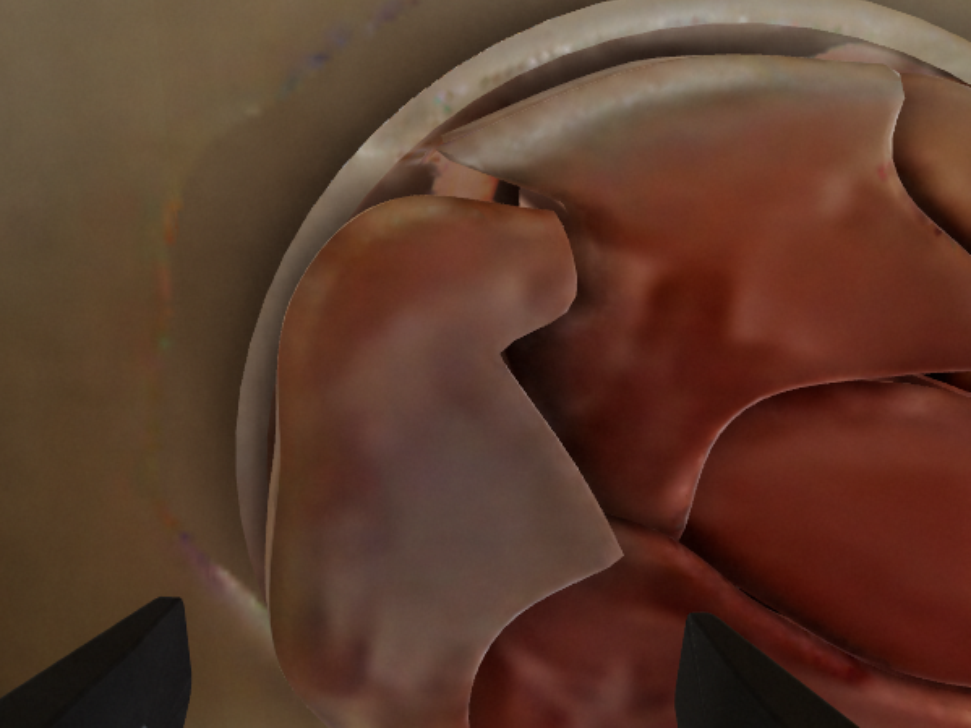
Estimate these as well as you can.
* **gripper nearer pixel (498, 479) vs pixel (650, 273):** Pixel (498, 479).
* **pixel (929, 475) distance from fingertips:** 0.08 m.
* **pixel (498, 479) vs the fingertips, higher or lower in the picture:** Higher.
